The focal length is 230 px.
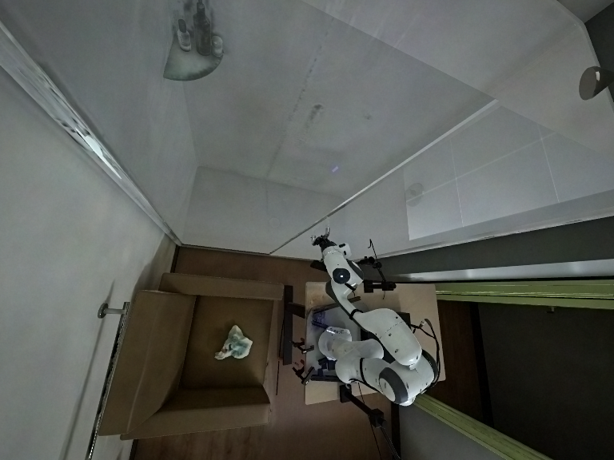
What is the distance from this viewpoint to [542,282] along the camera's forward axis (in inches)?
52.24

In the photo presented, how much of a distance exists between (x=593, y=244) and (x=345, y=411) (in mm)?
2170

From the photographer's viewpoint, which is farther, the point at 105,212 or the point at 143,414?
the point at 143,414

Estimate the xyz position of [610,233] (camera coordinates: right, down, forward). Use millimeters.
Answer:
(1026, 12, 768)

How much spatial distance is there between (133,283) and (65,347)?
1.480 feet

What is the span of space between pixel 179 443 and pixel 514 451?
85.33 inches

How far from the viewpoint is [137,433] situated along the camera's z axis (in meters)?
1.059

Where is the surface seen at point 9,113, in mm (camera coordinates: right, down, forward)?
(-499, -196, 381)

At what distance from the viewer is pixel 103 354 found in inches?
33.98

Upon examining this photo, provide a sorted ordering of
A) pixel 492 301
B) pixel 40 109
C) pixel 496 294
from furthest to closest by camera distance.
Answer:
pixel 492 301
pixel 496 294
pixel 40 109

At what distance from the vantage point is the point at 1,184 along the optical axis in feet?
1.268

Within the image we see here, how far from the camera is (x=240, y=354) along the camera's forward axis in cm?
143.8

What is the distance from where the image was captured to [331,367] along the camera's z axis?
1.350m

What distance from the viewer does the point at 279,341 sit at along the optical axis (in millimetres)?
2026

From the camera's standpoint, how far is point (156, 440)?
159.1 centimetres

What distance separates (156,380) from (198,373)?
15.06 inches

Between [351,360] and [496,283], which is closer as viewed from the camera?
[351,360]
